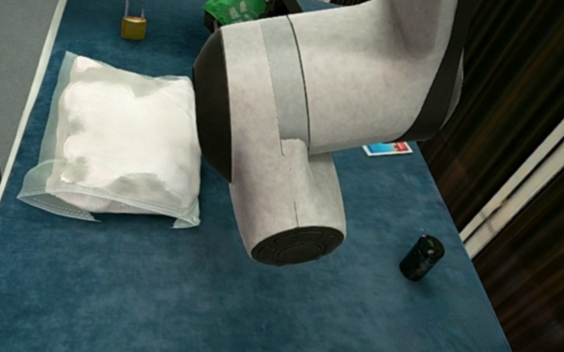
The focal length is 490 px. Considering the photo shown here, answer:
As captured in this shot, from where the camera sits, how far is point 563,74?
0.770m

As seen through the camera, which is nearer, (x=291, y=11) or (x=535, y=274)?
(x=291, y=11)

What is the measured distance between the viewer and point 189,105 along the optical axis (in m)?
0.689

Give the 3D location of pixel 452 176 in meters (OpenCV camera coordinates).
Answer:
(0.348, 0.000, 0.996)

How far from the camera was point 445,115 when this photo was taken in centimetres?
31.4

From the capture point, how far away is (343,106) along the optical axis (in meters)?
0.300

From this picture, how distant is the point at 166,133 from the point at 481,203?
61.1cm

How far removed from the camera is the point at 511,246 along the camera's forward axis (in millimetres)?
863

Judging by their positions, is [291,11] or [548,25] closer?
[291,11]

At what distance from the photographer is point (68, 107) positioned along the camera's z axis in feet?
2.058

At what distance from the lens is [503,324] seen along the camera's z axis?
0.899 m

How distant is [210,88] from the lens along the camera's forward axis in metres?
0.298

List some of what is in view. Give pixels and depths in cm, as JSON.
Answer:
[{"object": "white plastic bag", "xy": [52, 164], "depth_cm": 55.3}, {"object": "black cylinder", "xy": [414, 270], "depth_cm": 62.4}, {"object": "gold padlock", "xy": [134, 28], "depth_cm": 81.0}]

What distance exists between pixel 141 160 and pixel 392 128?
37.0 centimetres

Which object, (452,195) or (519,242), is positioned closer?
(519,242)

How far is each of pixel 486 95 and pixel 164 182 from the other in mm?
642

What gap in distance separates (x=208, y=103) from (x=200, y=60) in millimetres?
31

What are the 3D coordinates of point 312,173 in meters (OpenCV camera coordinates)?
(0.022, -0.002, 0.347)
